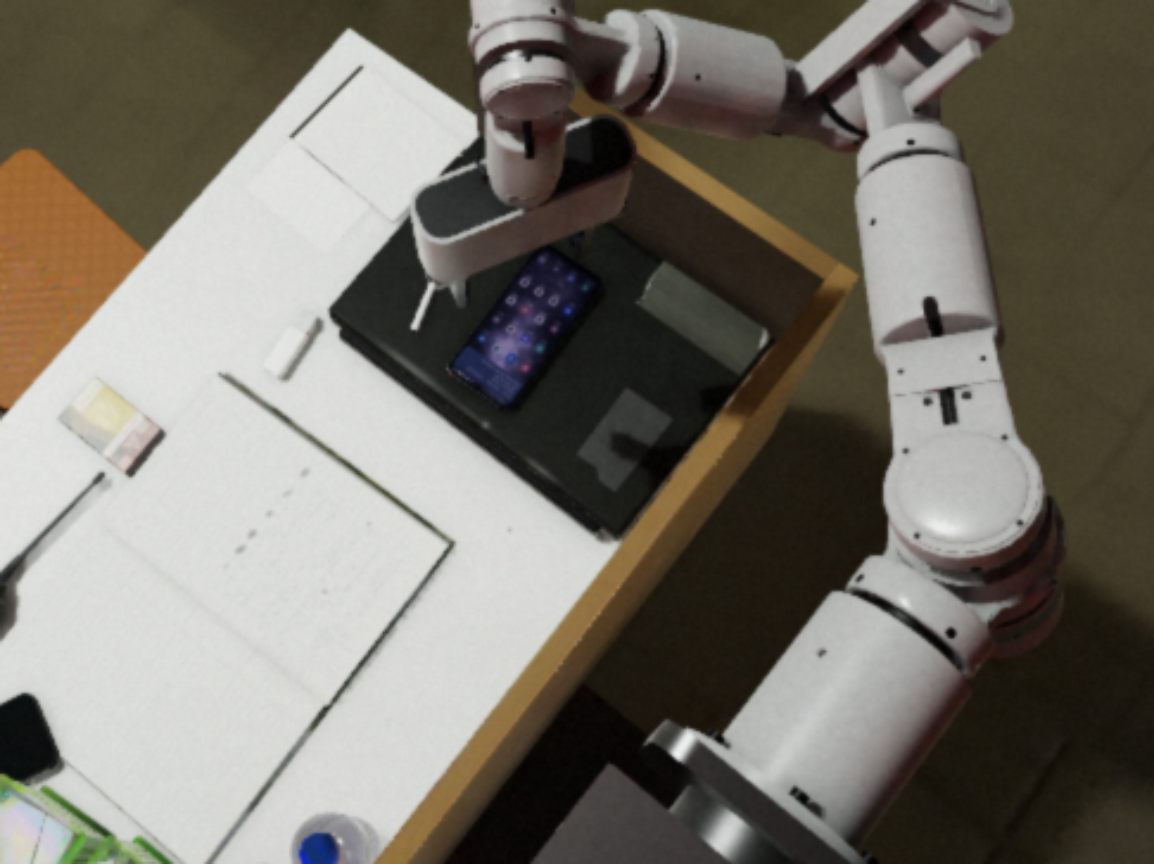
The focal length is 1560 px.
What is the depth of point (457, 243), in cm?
108.3
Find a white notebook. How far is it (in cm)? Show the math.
Pixel: (198, 554)
Opposite edges: (85, 779), (342, 458)
Size in the image = √((342 − 85)² + (779 − 458)²) = 411 px
True size ≈ 38.6 cm
Distance from the camera = focal length × true size ÷ size in the image = 1560 × 38.6 ÷ 411 = 146.5 cm
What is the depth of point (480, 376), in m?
1.504
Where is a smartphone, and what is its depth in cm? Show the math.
Pixel: (502, 359)
Opposite edges: (493, 303), (555, 349)
Size in the image = √((555 − 493)² + (349 − 303)²) = 77 px
True size ≈ 7.5 cm
Distance from the camera = focal length × true size ÷ size in the image = 1560 × 7.5 ÷ 77 = 151.9 cm
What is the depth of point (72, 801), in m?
1.464
